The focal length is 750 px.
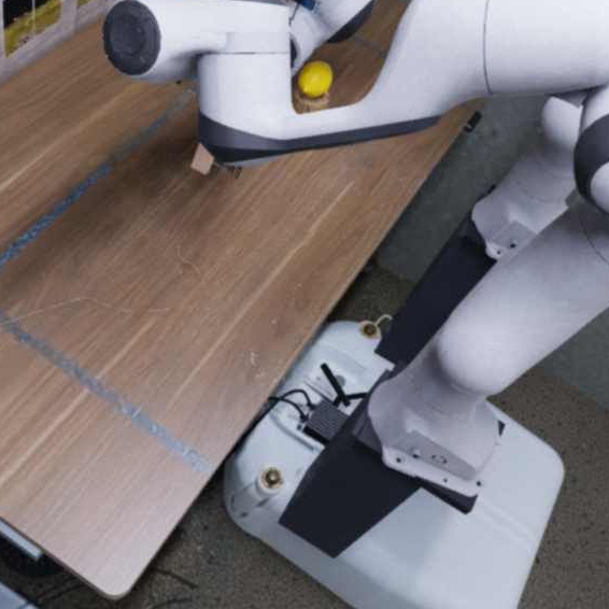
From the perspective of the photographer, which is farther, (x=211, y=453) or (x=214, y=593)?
(x=214, y=593)

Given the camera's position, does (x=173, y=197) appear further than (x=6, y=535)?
Yes

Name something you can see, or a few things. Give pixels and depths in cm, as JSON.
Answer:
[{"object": "yellow lemon", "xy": [312, 82], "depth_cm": 135.1}]

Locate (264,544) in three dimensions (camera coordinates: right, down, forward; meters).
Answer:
(-0.103, 0.611, 1.903)

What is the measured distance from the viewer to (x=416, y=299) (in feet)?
5.414

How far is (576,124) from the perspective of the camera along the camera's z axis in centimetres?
112.9

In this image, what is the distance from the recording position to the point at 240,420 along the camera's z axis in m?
1.131

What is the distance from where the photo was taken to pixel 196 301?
121.9cm

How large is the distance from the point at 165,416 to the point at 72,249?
0.325 metres

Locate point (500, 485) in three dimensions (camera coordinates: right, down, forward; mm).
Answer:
(458, 423, 1748)

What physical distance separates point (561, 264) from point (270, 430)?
3.357 feet

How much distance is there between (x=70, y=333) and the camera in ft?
3.712

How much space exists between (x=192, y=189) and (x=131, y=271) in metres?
0.211

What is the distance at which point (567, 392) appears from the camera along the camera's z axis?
242.1 centimetres

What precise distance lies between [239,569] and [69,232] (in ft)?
3.359

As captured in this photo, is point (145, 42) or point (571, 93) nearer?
point (571, 93)

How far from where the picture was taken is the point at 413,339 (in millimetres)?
1752

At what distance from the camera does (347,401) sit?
1.758m
